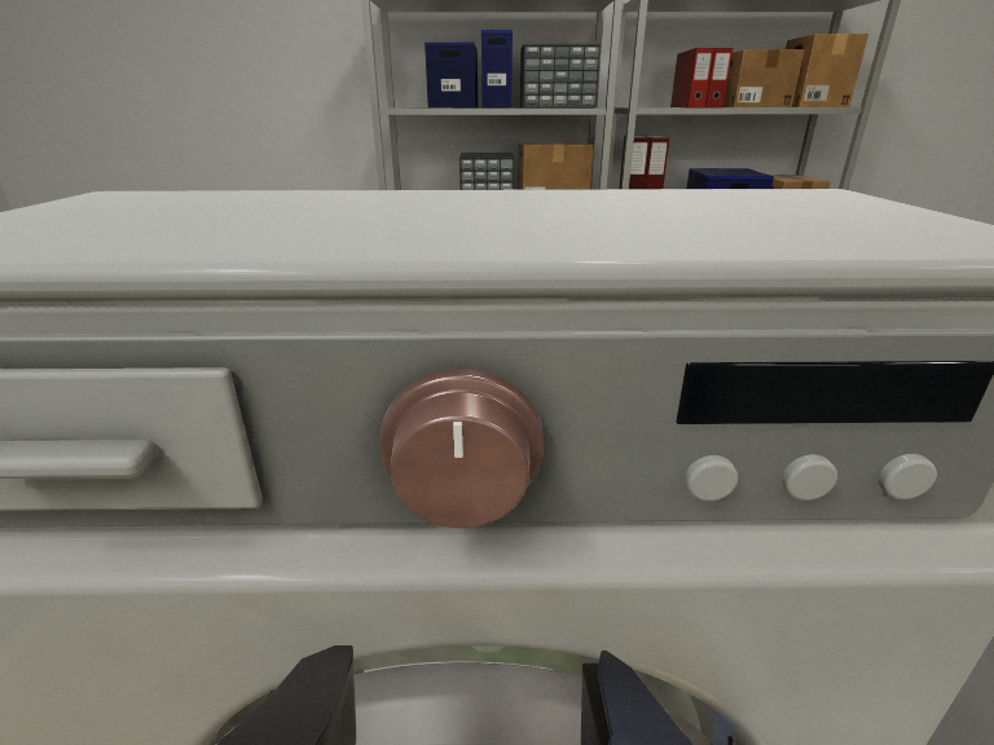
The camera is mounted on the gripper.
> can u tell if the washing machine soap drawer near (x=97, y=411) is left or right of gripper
left
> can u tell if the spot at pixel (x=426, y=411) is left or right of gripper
left
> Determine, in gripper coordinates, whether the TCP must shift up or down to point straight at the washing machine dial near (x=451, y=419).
up
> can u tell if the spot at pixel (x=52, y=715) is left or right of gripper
left
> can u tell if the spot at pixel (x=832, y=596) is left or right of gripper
right
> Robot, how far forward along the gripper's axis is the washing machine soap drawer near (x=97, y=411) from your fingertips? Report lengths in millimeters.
33 millimeters
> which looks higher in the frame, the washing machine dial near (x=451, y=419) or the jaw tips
the washing machine dial near (x=451, y=419)
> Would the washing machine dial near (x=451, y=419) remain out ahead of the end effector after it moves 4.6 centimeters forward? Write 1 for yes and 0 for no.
0
